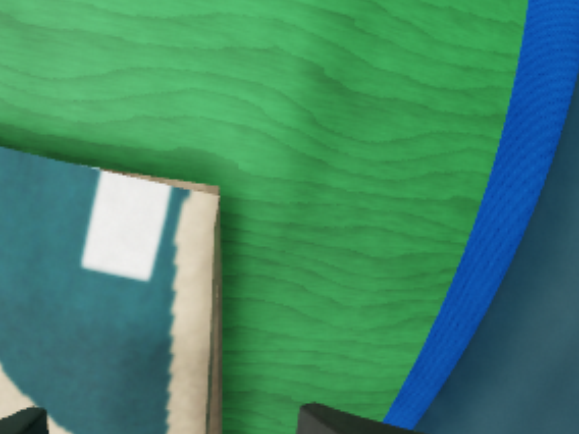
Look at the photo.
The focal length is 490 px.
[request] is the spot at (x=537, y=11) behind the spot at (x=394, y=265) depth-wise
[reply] yes
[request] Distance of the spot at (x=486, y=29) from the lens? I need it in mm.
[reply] 98 mm
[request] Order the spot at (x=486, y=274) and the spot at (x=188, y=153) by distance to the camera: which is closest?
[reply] the spot at (x=188, y=153)
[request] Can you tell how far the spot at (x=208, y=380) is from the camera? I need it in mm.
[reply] 100 mm
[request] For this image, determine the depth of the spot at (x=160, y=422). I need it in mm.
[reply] 100 mm
